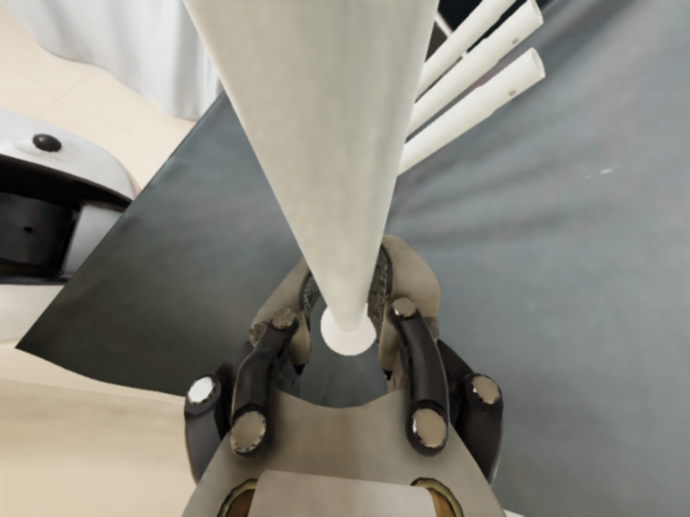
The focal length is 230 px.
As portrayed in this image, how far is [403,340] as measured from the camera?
0.236 feet

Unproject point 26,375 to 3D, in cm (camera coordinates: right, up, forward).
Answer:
(-28.5, -10.5, 20.8)

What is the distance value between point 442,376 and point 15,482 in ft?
0.70

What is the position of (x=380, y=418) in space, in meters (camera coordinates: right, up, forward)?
(0.009, -0.042, 0.061)

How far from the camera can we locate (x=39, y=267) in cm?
72.1

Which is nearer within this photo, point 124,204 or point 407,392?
point 407,392

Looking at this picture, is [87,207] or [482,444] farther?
[87,207]

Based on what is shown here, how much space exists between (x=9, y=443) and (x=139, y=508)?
2.96 inches

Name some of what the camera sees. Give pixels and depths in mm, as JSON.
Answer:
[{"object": "white leg segment", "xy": [463, 35], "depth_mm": 282}]

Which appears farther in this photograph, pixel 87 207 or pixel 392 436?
pixel 87 207

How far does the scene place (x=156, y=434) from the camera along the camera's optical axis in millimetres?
152

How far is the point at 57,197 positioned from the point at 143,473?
3.332 feet

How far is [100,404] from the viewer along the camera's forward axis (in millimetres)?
155

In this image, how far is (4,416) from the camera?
124mm

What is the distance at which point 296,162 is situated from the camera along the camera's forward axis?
0.03 metres

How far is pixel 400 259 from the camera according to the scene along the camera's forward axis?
3.41 inches

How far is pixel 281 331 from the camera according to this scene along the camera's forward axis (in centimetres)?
7.9

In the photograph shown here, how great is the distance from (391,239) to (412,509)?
0.253ft
